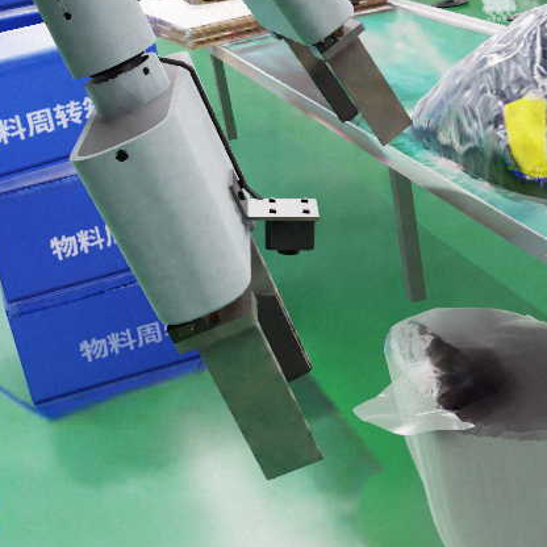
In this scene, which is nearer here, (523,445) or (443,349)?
(523,445)

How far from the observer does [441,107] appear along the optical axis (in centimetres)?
147.1

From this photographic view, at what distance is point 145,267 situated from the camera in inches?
19.27

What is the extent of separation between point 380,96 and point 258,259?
0.30 m

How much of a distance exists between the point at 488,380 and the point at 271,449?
950 millimetres

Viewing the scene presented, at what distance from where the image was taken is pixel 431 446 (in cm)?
151.0

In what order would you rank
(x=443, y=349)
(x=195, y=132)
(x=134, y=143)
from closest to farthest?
(x=134, y=143) < (x=195, y=132) < (x=443, y=349)

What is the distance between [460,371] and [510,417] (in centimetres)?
11.7

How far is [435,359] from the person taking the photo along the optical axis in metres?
1.54

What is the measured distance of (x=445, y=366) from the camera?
1.52m

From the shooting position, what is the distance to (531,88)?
1.26 meters

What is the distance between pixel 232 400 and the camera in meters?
0.54

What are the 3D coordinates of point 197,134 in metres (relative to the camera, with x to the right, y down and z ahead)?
(-0.034, -0.062, 0.519)

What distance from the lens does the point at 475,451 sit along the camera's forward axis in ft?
4.67

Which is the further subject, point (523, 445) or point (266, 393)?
point (523, 445)

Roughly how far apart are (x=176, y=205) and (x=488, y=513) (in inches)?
42.84

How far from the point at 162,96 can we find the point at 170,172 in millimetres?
60

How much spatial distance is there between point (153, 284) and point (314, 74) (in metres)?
0.50

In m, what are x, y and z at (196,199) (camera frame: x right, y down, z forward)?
(-0.032, -0.031, 0.482)

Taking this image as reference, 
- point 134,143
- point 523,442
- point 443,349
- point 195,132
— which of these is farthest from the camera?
point 443,349

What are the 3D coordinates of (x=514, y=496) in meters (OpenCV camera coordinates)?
(0.303, 0.280, 1.425)

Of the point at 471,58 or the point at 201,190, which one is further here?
the point at 471,58

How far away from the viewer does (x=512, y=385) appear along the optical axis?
4.740 feet
